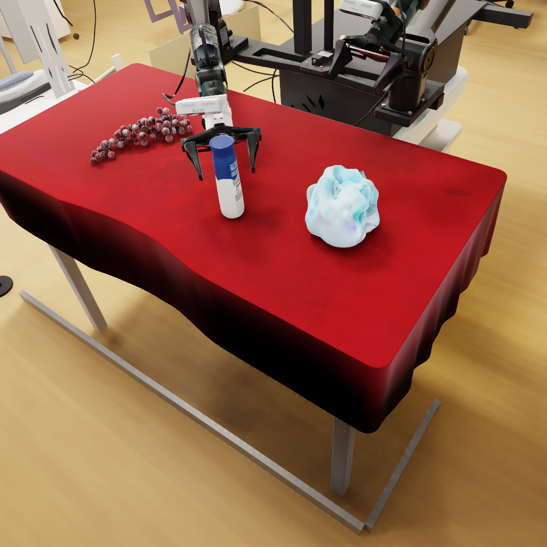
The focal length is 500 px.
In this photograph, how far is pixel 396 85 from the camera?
1147 mm

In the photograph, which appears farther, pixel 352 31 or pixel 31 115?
pixel 31 115

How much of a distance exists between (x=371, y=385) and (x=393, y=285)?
18.7cm

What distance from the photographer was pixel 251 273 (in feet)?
3.08

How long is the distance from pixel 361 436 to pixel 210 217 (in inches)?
33.13

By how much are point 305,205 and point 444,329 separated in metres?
0.91

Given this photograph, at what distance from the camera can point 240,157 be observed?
1.21 metres

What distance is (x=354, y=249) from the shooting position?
96.4cm

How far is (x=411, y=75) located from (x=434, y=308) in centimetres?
54.4

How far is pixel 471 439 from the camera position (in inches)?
57.28

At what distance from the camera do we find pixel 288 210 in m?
1.06

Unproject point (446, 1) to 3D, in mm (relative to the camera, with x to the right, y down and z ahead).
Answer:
(385, -607, 1108)

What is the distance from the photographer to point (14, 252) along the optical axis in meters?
2.15

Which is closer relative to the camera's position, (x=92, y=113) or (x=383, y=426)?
(x=92, y=113)

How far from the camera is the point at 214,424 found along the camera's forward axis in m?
1.49

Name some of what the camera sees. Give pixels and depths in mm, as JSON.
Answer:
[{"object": "light blue bath puff", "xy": [345, 206], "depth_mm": 904}]

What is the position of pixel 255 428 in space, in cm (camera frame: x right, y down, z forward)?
(-5.5, 47.6, 152.4)

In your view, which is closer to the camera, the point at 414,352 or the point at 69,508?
the point at 414,352
